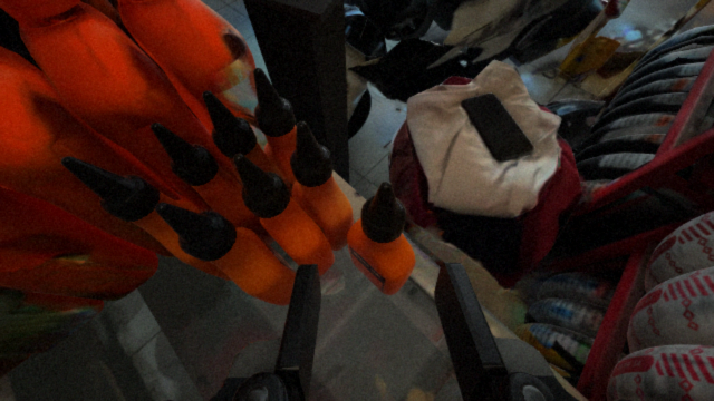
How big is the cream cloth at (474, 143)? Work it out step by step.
True size ≈ 28.5 cm
Edge pixels: (412, 155), (558, 129)
Apparent size = sqrt((558 - 412)^2 + (155 - 129)^2) = 148 px
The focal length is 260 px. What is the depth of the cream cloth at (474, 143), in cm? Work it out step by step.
Distance = focal length * true size / apparent size = 260 * 28.5 / 148 = 50.1 cm
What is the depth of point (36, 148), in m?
0.136
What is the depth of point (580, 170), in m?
0.906
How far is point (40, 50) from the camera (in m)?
0.147
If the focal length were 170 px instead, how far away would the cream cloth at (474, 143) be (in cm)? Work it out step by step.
Distance = focal length * true size / apparent size = 170 * 28.5 / 148 = 32.7 cm
